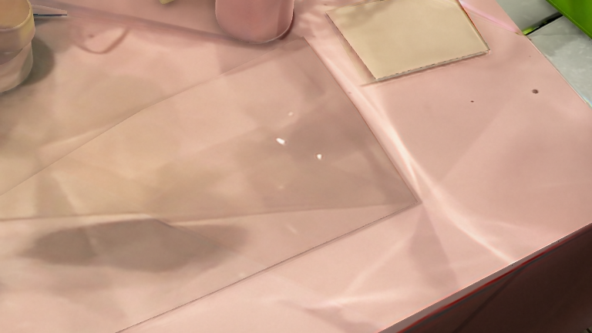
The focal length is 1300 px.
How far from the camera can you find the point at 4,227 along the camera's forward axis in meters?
1.02

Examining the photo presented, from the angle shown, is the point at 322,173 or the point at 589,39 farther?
the point at 589,39

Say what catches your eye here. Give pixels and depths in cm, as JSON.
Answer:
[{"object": "clear sheet", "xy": [129, 240], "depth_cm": 102.2}, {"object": "cream square", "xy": [442, 29], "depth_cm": 117.2}]

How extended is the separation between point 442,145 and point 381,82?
8.2cm

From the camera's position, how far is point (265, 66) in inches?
44.64

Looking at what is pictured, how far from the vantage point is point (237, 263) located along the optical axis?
39.99 inches

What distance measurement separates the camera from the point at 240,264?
101.5 cm

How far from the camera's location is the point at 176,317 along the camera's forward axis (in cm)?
98.8

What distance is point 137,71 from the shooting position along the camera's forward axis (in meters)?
1.13

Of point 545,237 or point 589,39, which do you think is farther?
point 589,39

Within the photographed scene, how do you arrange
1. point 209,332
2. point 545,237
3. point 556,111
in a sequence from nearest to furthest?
point 209,332 → point 545,237 → point 556,111

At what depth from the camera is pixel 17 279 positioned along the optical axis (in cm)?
99.5

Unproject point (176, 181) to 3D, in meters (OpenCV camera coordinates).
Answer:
(-0.098, 0.012, 1.057)

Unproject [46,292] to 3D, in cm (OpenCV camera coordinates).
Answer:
(-19.0, 9.6, 99.0)

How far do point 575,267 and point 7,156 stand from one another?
49.3cm

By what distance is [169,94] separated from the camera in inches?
43.85

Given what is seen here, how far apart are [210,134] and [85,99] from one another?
11.3 cm

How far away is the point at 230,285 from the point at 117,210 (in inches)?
4.42
